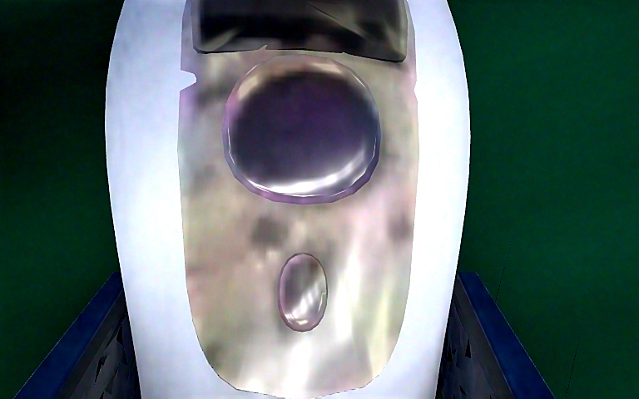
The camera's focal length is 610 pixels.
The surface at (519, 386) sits 3.4 inches from the camera.
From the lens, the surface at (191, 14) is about 4.0 inches away.
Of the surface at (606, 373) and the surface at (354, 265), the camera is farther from the surface at (606, 373).
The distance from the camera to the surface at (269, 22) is 3.9 inches.
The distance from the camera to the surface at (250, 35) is 3.9 inches.
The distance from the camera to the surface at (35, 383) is 3.4 inches.
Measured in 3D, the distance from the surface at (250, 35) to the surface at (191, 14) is 0.4 inches.
